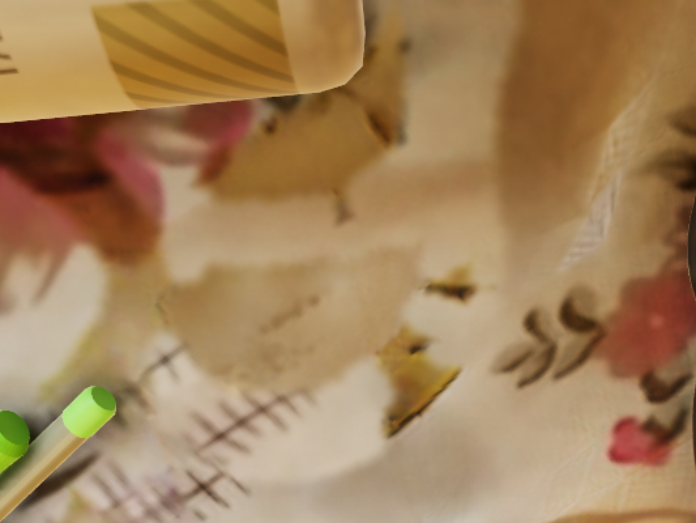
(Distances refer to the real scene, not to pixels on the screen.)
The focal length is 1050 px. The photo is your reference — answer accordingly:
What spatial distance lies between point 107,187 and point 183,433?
0.05 m

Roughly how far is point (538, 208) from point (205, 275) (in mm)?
67

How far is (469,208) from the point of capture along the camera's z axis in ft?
0.68

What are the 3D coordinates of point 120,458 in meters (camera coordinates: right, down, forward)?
(-0.047, 0.041, 0.225)

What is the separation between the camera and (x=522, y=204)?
0.20 meters

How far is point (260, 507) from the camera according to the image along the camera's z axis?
0.23m

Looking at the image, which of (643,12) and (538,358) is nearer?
(643,12)

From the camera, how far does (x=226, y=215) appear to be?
210 millimetres

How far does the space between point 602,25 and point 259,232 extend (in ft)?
0.26

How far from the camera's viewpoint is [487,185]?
7.99 inches

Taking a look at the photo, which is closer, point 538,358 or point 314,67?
point 314,67

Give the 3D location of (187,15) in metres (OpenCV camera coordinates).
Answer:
(-0.021, -0.033, 0.141)

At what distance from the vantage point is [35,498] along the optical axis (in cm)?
22.8

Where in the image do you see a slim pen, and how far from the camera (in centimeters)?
(58, 442), 21.5 centimeters

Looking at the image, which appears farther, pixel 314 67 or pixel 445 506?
pixel 445 506

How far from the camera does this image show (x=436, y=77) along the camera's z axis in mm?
199

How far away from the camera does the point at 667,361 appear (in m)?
0.22

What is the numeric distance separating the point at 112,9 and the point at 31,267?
8.5cm
